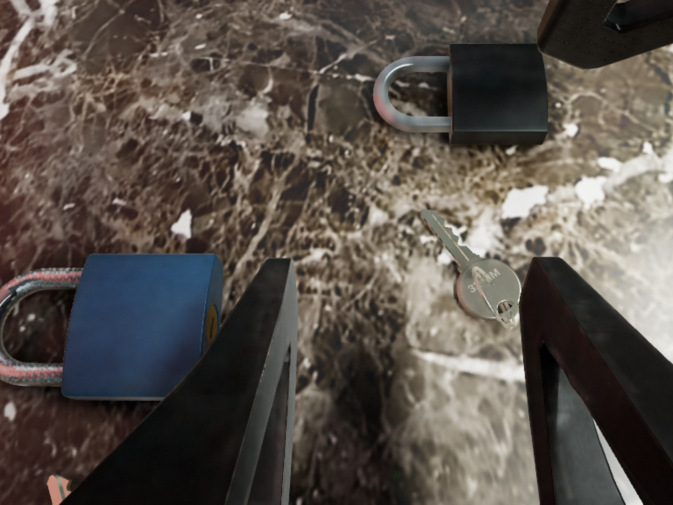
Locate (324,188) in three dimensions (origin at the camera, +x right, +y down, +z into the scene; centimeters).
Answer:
(-0.3, -1.9, 17.8)

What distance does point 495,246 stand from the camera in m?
0.167

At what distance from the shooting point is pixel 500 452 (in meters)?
0.146

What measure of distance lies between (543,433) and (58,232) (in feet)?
0.481

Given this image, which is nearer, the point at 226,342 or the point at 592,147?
the point at 226,342

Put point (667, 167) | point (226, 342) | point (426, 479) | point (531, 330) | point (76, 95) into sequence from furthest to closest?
point (76, 95) → point (667, 167) → point (426, 479) → point (531, 330) → point (226, 342)

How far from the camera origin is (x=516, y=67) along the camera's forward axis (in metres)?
0.174

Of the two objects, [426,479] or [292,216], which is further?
[292,216]

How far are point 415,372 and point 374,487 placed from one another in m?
0.030

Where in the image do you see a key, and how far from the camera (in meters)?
(477, 283), 0.147 meters

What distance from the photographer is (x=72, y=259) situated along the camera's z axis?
175 millimetres

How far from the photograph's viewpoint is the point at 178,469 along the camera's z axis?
59 millimetres

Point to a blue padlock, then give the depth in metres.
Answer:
(138,328), 0.149 metres

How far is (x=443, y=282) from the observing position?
164mm

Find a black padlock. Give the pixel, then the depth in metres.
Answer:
(485, 78), 0.173 metres

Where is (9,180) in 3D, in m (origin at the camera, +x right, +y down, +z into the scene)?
(-0.100, -0.022, 0.187)

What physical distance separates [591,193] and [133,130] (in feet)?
0.464

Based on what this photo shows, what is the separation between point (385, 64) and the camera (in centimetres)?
19.5

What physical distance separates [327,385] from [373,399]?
0.041 feet

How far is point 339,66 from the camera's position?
19.6 centimetres
